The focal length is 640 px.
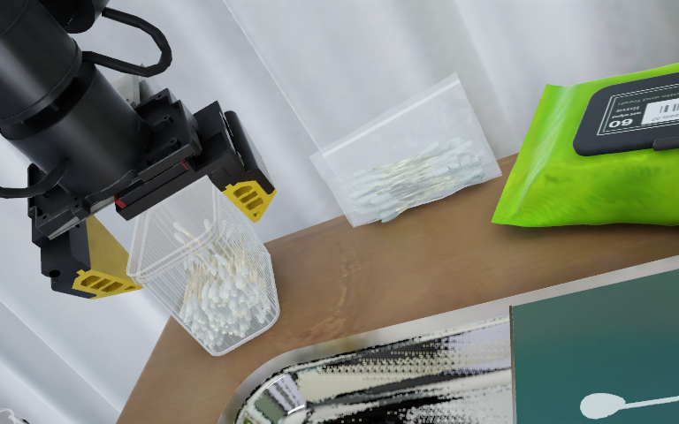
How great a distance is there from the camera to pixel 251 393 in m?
0.325

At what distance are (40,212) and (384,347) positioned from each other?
0.658 feet

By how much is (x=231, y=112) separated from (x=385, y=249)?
0.431ft

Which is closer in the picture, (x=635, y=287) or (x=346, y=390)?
(x=635, y=287)

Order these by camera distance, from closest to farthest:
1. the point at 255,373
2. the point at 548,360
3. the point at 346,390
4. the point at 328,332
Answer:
the point at 548,360 → the point at 346,390 → the point at 255,373 → the point at 328,332

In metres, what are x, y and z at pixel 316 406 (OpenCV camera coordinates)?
(-0.012, 0.099, 0.324)

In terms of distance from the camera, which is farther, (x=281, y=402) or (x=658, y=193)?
(x=281, y=402)

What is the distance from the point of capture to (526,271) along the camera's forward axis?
0.334 meters

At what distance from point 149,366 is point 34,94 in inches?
8.85

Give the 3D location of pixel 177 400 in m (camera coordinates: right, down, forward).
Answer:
(-0.101, 0.118, 0.398)

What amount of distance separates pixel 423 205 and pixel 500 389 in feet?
0.574

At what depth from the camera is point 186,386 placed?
1.327 ft

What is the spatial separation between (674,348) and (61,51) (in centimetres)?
27.5

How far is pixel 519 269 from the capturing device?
33.8 cm

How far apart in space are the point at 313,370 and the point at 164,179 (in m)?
0.127

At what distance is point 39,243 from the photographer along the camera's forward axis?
36.7 cm

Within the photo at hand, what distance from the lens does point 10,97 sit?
0.286m

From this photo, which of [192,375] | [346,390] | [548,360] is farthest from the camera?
[192,375]

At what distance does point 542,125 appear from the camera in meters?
0.391

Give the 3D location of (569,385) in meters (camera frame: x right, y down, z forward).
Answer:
(0.062, 0.047, 0.173)

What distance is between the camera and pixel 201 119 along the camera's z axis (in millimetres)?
384

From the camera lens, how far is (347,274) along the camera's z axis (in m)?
0.415

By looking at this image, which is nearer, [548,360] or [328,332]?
[548,360]
